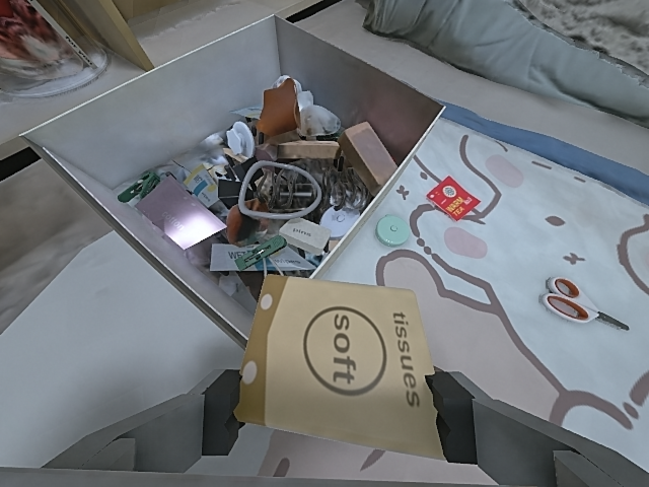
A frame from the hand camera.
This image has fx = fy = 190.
[request] Depth to the yellow pocket tissue pack located at (295, 362), please.
[reply] About 0.072m
[request] does the brown block located at (374, 155) sit further than 0.1m away from the lens
[reply] Yes
[request] What's the distance to the surface at (245, 155) from the camera position?
[reply] About 0.267m
[request] Estimate the real-world distance between the brown block located at (374, 155) and the surface at (469, 271).
[reply] About 0.210m
